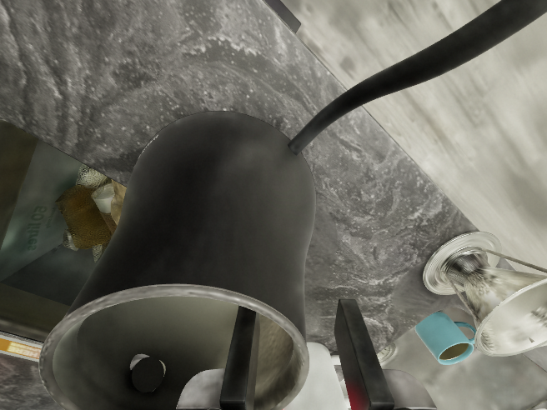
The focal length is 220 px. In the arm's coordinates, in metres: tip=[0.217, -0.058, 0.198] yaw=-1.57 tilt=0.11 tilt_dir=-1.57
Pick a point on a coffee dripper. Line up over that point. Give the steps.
Coffee dripper: pixel (531, 321)
Going straight down, the gripper lands at: (276, 213)
Error right in the image ≈ 0.269 m
Error up in the image ≈ -0.124 m
Image right, in the arm's axes = (cos(yaw), sin(yaw)) = (cos(-1.57), sin(-1.57)) = (0.001, -1.000)
Image up, in the arm's axes = (-sin(yaw), cos(yaw)) = (1.000, 0.001)
Move = error right * image right + error up * image up = 0.269 * (0.001, -1.000) + (-0.124) * (1.000, 0.001) = (-0.124, -0.269) m
New position = tip + move = (0.217, -0.058) + (-0.124, -0.269) = (0.093, -0.327) m
Length of the move = sqrt((-0.124)^2 + (-0.269)^2) = 0.296 m
Lined up before moving (within 0.02 m)? 0.296 >= 0.02, so no
